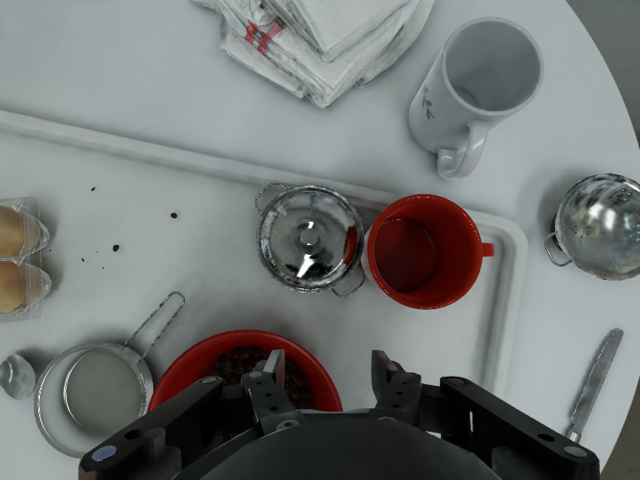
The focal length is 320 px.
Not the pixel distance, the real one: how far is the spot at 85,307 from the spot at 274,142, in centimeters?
25.5 cm.
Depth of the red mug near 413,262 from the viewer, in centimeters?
33.0 cm.
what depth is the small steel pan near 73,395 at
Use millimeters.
315 mm.
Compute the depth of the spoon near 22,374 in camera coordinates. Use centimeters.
31.1 cm.
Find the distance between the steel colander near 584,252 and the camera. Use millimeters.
331 mm.
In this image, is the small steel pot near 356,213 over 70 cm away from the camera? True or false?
False.
